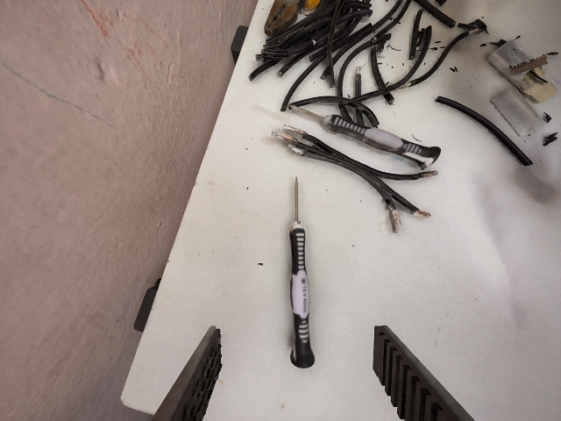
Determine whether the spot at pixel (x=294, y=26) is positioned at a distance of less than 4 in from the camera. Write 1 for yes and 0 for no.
0

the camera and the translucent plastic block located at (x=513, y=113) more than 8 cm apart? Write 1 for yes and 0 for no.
1

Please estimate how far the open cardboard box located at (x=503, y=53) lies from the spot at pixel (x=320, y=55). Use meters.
~0.186 m

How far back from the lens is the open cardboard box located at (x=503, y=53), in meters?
~0.165 m

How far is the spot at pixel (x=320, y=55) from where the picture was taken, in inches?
~6.6 in

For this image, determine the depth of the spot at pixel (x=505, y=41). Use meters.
~0.174 m

